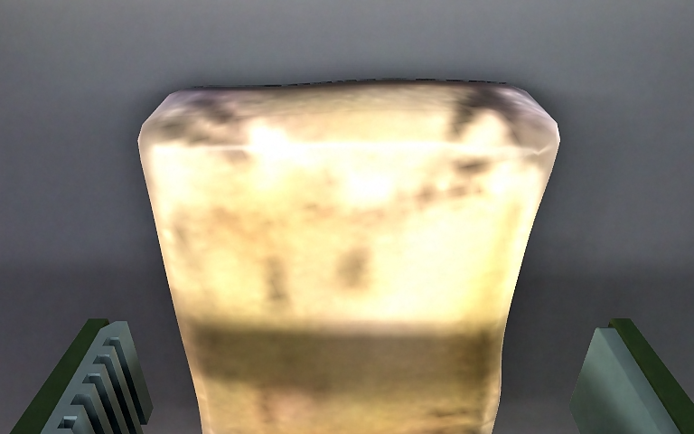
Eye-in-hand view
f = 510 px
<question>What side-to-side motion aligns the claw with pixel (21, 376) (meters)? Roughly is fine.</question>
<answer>Around 0.10 meters left.</answer>
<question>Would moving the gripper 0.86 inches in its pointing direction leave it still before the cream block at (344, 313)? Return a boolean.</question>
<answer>False</answer>
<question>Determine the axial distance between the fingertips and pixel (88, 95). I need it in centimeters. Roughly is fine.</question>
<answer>4 centimeters ahead.</answer>
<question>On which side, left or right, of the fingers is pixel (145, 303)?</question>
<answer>From what I can see, left.</answer>
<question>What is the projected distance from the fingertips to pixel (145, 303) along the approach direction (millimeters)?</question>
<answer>About 36 millimeters, forward only.</answer>
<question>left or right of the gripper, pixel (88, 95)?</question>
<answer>Left, as far as I can tell.</answer>
